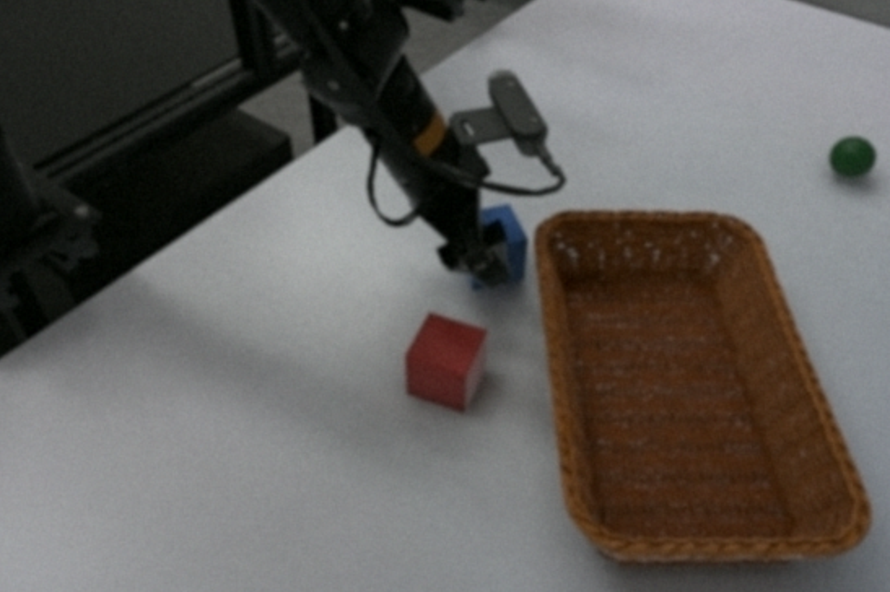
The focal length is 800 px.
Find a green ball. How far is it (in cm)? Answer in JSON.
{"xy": [856, 156], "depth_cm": 78.3}
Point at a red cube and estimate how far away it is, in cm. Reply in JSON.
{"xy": [453, 374], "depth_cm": 56.7}
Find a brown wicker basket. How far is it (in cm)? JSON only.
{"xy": [763, 358], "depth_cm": 59.6}
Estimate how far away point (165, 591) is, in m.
0.495
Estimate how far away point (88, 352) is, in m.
0.632
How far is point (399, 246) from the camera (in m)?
0.728
